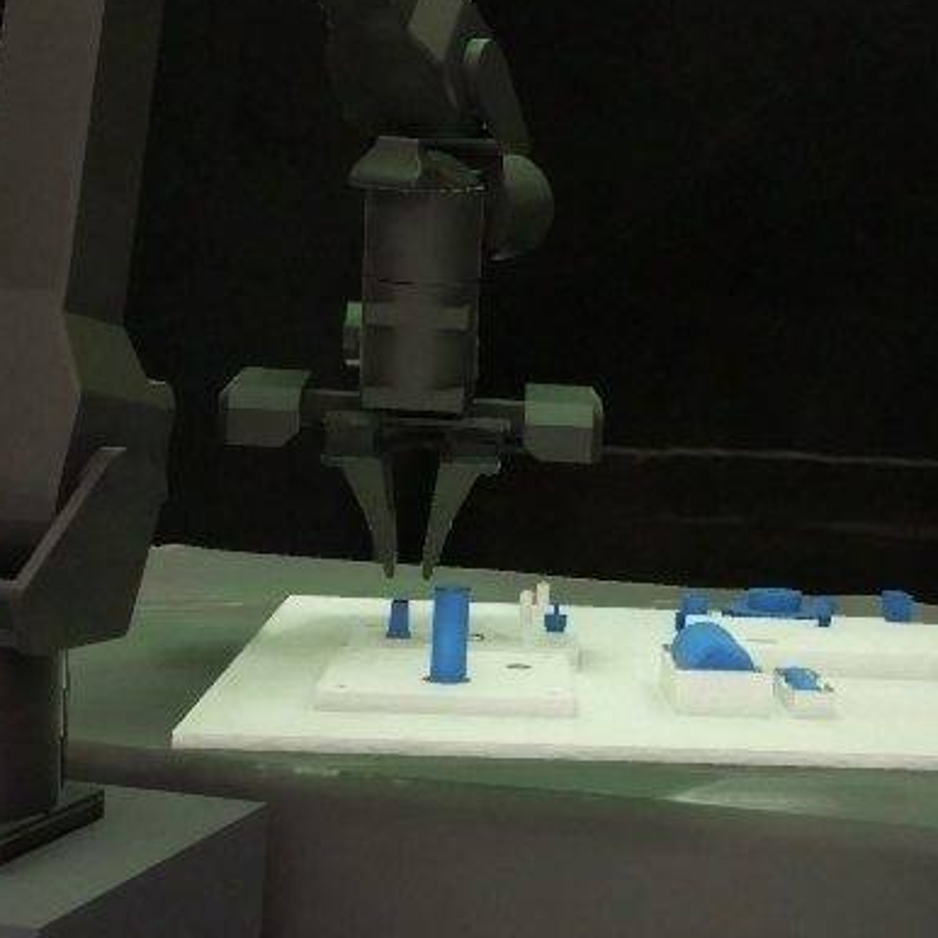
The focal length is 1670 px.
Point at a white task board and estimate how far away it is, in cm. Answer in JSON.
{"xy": [589, 681], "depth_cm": 79.9}
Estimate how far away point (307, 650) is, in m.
0.844
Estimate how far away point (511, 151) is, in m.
0.823
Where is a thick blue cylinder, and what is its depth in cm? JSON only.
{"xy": [722, 650], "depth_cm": 73.7}
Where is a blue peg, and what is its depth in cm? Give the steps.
Location: (450, 628)
Opposite edges: (447, 682), (452, 583)
Span in the image = sqrt((452 - 447)^2 + (682 - 583)^2) = 99 px
Actual span: about 4.3 cm
Distance from the camera = focal length * actual span / span in the image = 1670 * 4.3 / 99 = 72.5 cm
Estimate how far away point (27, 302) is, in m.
0.534
